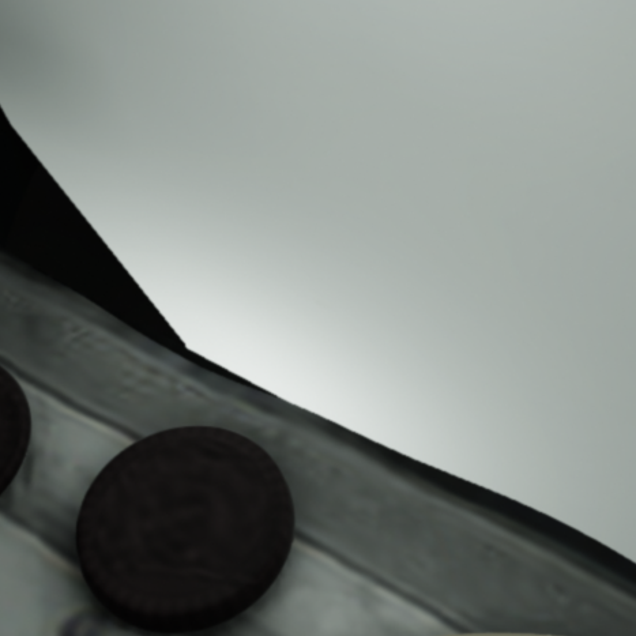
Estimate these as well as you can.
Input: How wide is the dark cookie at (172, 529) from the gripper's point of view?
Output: 1.7 inches
